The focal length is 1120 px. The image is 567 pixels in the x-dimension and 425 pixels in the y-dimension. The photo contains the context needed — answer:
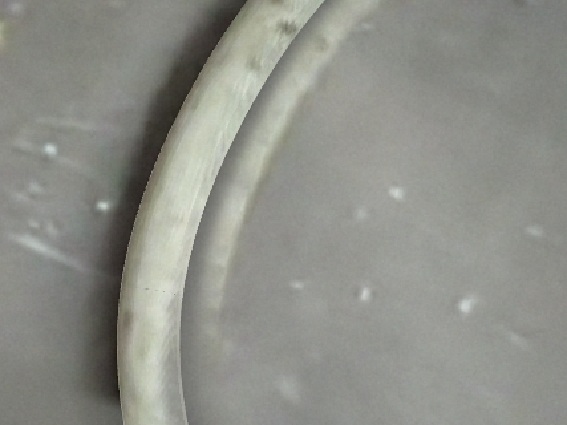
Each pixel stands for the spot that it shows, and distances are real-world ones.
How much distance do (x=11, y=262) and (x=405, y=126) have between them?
2.59 inches

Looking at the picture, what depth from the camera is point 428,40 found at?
0.185 m

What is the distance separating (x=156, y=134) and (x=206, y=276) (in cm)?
2.4

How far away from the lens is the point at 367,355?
0.572 feet

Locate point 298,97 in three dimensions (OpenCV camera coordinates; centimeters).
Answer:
(0.2, -1.8, 18.0)

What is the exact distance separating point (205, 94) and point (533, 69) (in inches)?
2.22

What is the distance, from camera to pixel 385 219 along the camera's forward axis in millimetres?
179

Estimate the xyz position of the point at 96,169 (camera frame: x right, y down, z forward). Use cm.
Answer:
(-2.9, -0.7, 17.3)

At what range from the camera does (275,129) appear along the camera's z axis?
7.04 inches

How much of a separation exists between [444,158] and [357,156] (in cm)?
1.4

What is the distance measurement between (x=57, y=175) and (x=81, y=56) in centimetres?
2.0

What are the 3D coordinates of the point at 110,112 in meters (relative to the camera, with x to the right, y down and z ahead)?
(-0.027, -0.016, 0.175)

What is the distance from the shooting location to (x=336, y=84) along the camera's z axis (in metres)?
0.182

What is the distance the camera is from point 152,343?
156mm

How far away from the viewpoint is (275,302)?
17.4 centimetres

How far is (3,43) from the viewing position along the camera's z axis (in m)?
0.175

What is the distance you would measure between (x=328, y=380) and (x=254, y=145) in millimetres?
39

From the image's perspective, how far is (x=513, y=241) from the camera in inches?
7.13
